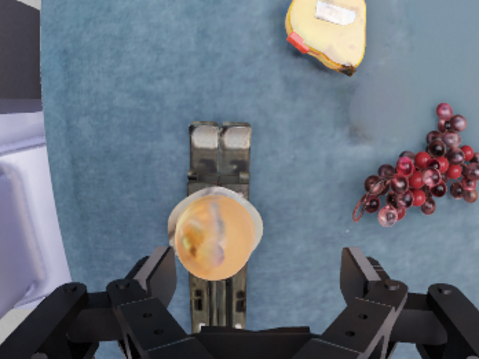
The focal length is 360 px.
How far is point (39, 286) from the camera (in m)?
0.49
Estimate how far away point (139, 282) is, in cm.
12.0
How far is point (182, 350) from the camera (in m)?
0.07
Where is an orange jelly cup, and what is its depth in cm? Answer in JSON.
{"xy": [225, 216], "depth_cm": 27.3}
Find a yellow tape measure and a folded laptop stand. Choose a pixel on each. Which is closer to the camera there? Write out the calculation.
Yellow tape measure: at (331, 13), depth ≈ 27.4 cm
Folded laptop stand: at (208, 146), depth ≈ 31.4 cm
Compare the depths: 27.4 < 31.4
Closer to the camera: yellow tape measure
